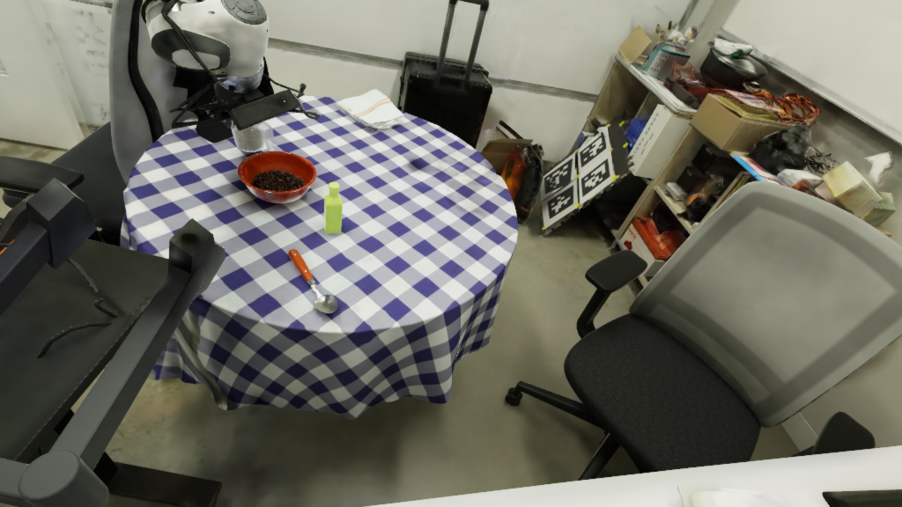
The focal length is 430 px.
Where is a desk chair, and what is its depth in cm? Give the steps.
Pixel: (774, 285)
Edge pixels: (593, 426), (852, 214)
Apparent size = sqrt((852 - 593)**2 + (426 - 214)**2) = 335 px
Real size ~ 75.7 cm
Distance = focal length * real size / apparent size = 430 * 75.7 / 335 = 97.2 cm
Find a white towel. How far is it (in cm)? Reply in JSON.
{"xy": [383, 117], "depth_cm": 130.9}
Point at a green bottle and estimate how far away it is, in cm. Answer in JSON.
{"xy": [335, 201], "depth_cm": 88.2}
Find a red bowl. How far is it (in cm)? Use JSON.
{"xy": [298, 166], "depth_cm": 102.7}
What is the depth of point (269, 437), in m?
1.307
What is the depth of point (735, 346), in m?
1.166
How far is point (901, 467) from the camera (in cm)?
81.0
